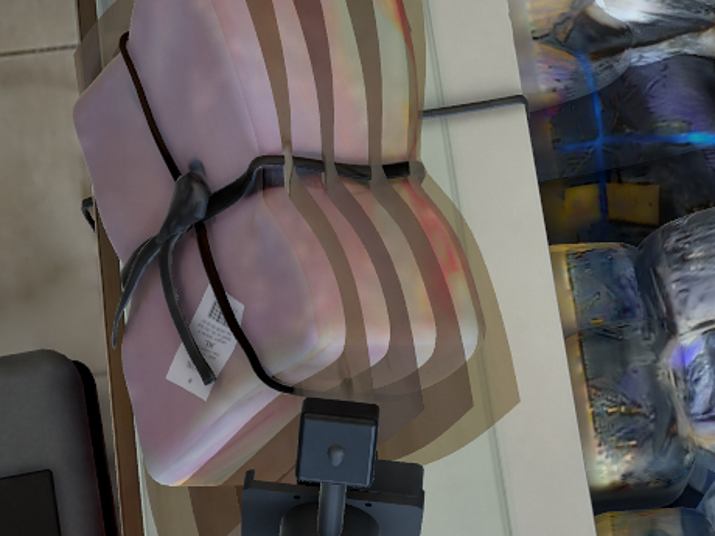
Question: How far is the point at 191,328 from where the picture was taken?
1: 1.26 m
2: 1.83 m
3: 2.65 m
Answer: 1

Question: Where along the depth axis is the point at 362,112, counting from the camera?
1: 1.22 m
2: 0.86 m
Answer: 1

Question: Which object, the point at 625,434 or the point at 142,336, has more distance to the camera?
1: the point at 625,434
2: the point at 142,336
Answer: 1

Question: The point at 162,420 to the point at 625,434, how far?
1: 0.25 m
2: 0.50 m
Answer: 2

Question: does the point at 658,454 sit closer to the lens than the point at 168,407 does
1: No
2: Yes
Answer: 1

